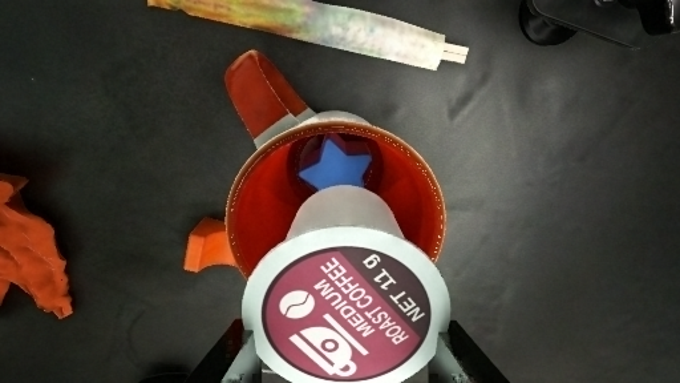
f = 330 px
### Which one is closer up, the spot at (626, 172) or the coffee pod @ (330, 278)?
The coffee pod @ (330, 278).

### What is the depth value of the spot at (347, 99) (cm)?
22.6 cm, roughly.

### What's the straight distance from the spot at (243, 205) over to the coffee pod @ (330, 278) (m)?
Best guess: 0.075 m.

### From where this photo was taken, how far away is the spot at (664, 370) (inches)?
12.4 in or so.

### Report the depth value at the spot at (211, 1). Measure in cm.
20.0 cm from the camera.

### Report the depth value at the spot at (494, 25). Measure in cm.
About 21.2 cm from the camera.

